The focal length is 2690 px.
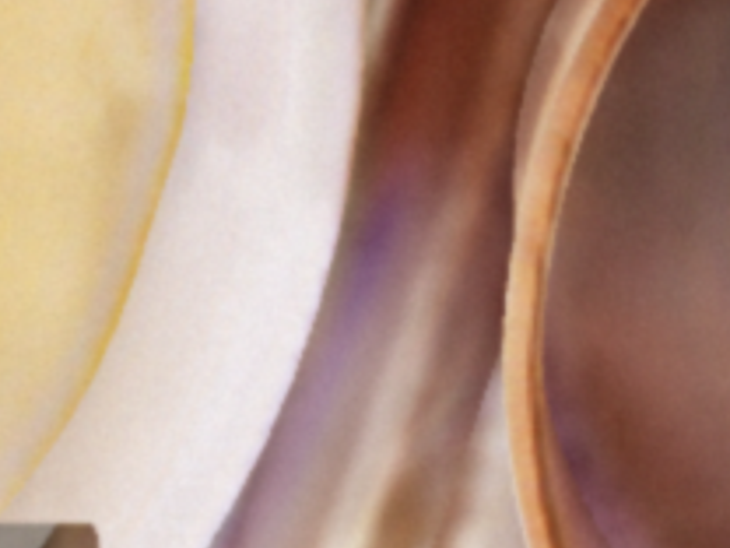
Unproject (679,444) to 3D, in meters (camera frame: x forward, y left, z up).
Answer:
(0.287, -0.034, -0.018)

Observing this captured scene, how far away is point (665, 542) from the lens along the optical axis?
0.949ft

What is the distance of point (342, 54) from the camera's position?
278 mm

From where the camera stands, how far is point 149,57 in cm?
30.3

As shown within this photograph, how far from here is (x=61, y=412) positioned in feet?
1.02

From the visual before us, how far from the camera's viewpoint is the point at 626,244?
284mm

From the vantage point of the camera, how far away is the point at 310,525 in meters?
0.34

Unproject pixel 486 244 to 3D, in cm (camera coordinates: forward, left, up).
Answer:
(35.6, -1.6, 0.4)

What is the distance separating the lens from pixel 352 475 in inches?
13.54

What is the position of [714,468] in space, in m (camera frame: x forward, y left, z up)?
(0.288, -0.038, -0.021)

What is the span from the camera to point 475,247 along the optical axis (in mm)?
355

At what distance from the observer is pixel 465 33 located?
0.32m

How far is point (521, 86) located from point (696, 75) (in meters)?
0.07
